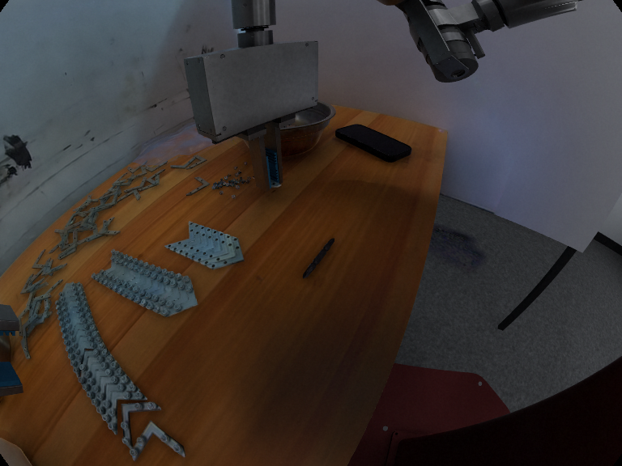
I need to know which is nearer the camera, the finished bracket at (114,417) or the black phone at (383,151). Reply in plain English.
The nearer to the camera, of the finished bracket at (114,417) and the black phone at (383,151), is the finished bracket.
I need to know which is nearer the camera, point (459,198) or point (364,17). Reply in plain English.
The nearer to the camera, of point (459,198) and point (364,17), is point (364,17).
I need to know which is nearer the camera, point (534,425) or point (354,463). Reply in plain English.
The nearer to the camera, of point (534,425) and point (354,463), is point (534,425).
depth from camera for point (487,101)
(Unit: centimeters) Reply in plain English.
Seen from the camera, point (487,101) lies at a depth of 47.2cm.
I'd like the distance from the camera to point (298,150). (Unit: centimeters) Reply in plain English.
The z-distance from the camera to point (298,150) is 43.1cm.
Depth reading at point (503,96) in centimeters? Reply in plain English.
The distance from the camera to point (503,96) is 44.2cm.
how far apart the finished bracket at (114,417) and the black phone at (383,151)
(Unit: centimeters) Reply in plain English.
The real-world distance between the finished bracket at (114,417) and the black phone at (383,151) is approximately 51.7cm.
